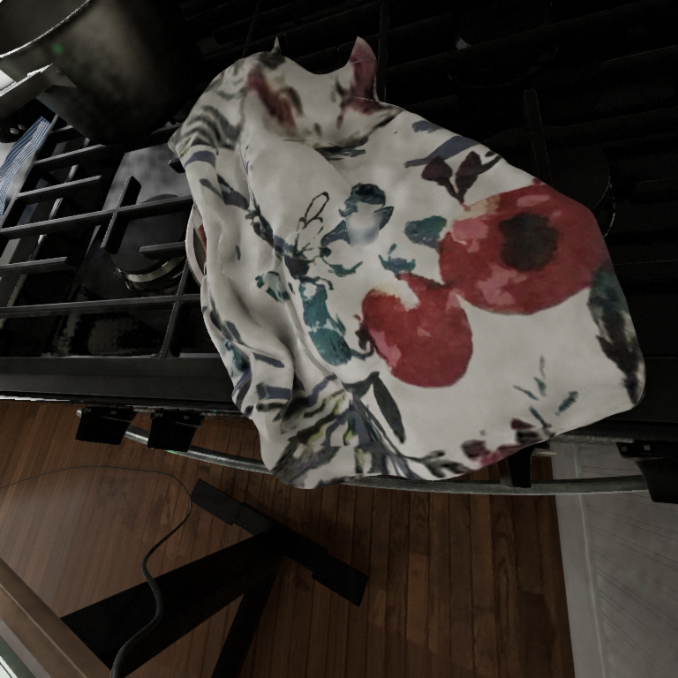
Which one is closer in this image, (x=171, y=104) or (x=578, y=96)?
(x=578, y=96)

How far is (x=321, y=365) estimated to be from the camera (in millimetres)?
158

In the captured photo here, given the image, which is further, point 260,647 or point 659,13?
point 260,647

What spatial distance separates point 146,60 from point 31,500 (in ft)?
6.202

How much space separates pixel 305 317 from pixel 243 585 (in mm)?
907

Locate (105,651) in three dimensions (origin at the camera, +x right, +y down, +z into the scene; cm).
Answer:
(-33.2, 44.3, 44.6)

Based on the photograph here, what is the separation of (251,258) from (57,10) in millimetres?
424

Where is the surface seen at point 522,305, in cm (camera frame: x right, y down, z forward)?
(6.9, -1.2, 11.8)

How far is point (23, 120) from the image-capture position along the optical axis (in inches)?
18.42

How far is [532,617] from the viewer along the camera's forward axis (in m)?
0.815

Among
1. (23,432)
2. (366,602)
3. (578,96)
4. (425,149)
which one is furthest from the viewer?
(23,432)

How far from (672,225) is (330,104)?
250mm

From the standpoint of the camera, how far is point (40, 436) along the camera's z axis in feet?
4.931

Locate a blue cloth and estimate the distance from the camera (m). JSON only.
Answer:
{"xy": [36, 139], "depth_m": 0.389}

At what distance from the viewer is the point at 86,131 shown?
0.319 metres

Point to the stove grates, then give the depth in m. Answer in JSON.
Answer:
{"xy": [507, 48], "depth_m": 0.239}

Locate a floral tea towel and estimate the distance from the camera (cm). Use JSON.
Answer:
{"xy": [401, 274], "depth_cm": 13.2}

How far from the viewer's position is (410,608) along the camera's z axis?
891 mm

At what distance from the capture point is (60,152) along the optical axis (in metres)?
0.452

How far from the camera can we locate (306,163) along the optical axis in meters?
0.168
